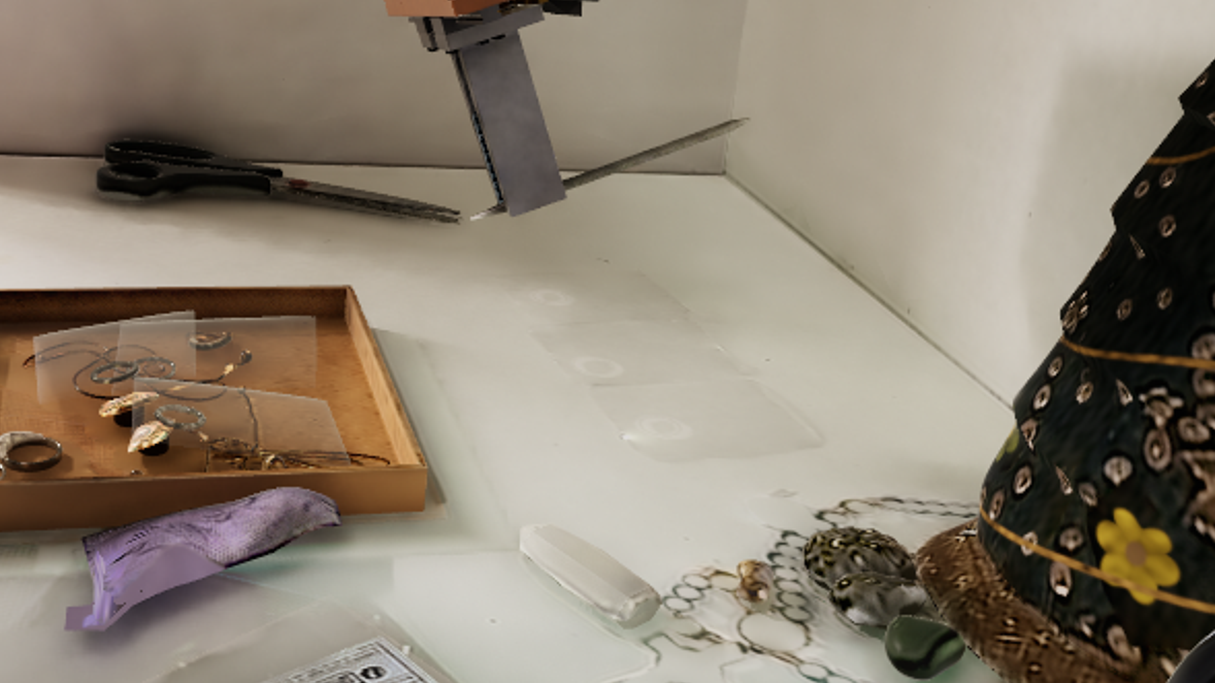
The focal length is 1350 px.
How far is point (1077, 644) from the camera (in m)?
0.381
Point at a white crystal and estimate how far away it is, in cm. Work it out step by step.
Pixel: (553, 545)
Opposite edges: (520, 528), (653, 616)
Size in pixels = √((653 - 520)² + (616 - 528)²) = 159 px
Physical size ≈ 5.1 cm
Depth = focal length × physical size / size in pixels = 1350 × 5.1 / 159 = 43.3 cm
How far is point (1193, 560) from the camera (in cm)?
35.5
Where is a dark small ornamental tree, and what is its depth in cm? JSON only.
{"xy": [1170, 349], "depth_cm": 36.7}
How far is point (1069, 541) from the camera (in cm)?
38.8
